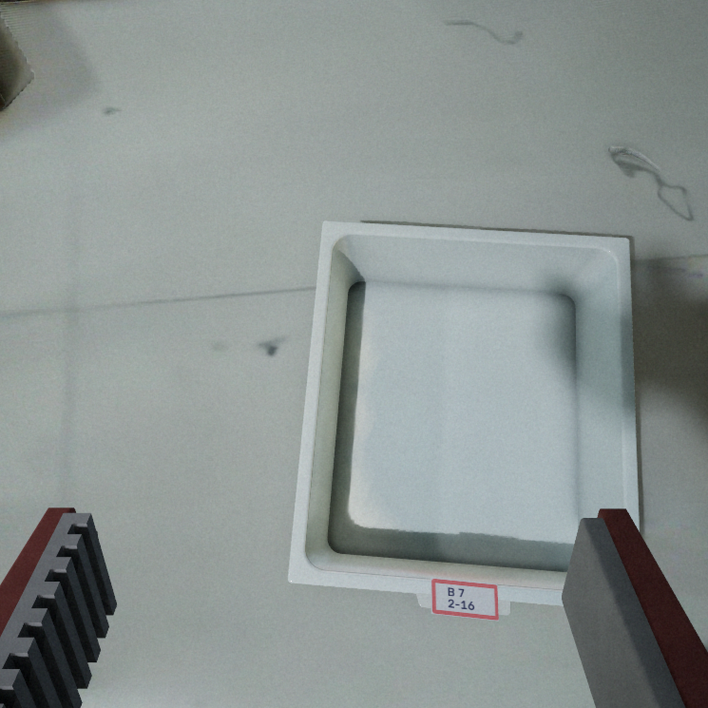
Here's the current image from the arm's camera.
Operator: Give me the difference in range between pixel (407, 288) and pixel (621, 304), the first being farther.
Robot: 9.6 cm
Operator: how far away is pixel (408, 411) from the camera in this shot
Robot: 60.2 cm
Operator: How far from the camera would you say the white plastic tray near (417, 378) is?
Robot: 61.0 cm
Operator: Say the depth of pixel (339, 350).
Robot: 60.2 cm
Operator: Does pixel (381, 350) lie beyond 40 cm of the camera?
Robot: yes
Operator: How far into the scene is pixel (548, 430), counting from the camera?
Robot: 59.4 cm
